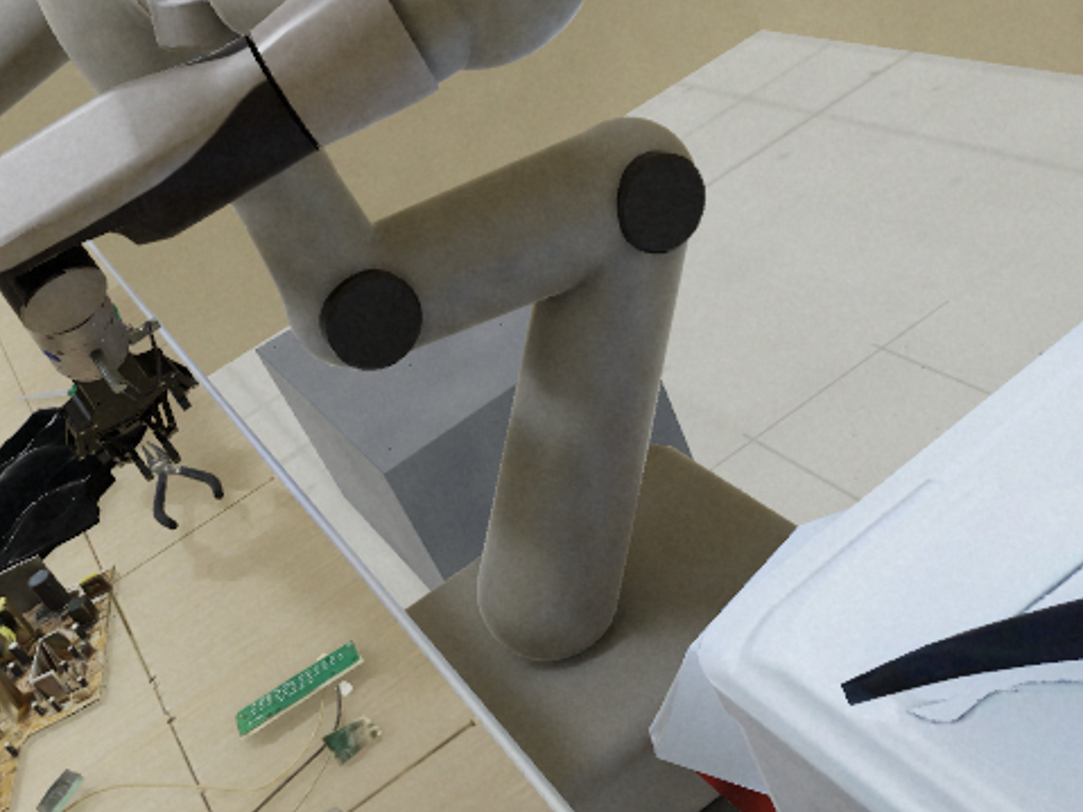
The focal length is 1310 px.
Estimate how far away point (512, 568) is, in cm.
156.9
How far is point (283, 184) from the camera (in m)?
1.26
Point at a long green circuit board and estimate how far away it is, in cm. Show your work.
Pixel: (281, 700)
Opposite edges: (237, 727), (357, 649)
Span in the image = √((357 − 237)² + (727 − 649)²) = 143 px
True span ≈ 9.5 cm
Distance from the camera = focal length × true span / span in the image = 1310 × 9.5 / 143 = 87.0 cm
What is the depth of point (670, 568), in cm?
168.4
